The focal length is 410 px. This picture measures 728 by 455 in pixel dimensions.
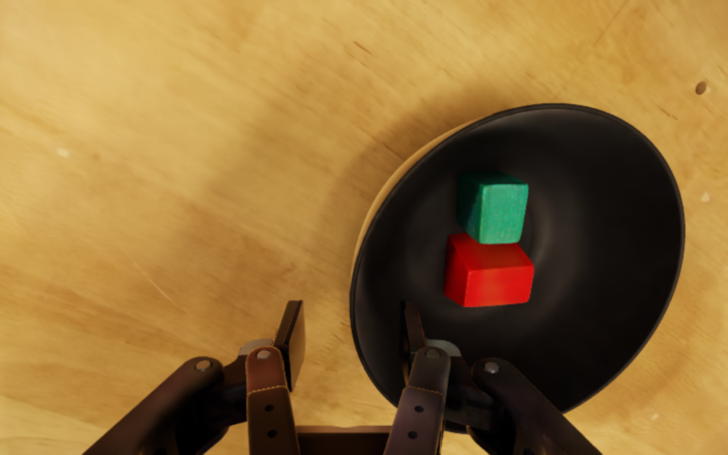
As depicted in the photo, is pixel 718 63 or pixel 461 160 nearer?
pixel 461 160

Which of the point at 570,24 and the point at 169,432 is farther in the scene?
the point at 570,24

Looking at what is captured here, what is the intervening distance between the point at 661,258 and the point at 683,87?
0.116 m

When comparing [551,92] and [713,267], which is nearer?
[551,92]

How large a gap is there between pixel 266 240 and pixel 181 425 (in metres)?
0.114

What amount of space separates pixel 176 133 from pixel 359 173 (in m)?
0.096

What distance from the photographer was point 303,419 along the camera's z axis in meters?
0.277

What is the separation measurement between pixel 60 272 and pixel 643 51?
1.140 feet

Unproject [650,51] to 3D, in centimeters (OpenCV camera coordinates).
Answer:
(16.9, -10.3, 24.2)

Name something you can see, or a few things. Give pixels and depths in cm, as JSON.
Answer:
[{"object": "red cube", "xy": [482, 271], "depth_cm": 22.1}, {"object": "green cube", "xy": [496, 206], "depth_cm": 21.1}]

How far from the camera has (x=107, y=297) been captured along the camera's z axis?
225 millimetres

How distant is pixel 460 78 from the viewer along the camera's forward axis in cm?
22.5

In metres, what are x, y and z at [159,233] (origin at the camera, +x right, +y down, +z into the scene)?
(-0.109, 0.003, 0.220)

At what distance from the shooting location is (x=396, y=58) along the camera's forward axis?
0.706ft

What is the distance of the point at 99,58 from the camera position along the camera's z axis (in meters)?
0.190

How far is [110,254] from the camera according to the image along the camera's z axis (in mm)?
218

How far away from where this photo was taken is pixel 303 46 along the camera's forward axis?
0.205 metres

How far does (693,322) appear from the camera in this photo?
1.052 feet
